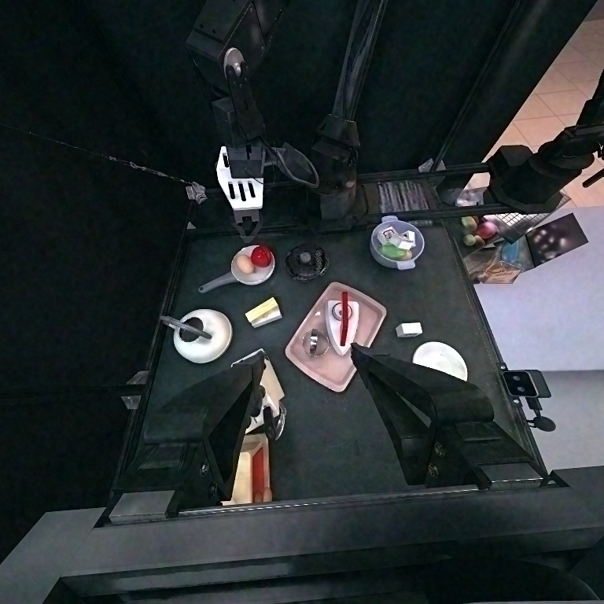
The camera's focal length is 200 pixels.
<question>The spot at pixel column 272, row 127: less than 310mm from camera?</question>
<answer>No.</answer>
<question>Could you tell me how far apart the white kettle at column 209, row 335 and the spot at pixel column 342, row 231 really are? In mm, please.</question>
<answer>400</answer>
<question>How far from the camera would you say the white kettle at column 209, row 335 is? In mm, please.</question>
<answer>384</answer>
